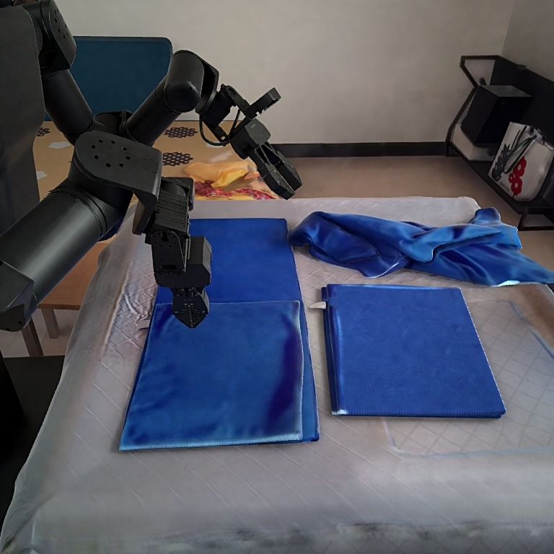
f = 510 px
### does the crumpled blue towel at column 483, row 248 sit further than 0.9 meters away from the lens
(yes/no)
yes

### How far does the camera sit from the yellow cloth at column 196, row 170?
2.481 meters

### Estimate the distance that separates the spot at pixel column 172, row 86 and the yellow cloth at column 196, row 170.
1.450 meters

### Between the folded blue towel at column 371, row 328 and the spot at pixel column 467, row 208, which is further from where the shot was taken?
the spot at pixel column 467, row 208

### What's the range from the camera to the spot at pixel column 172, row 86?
1.047 meters

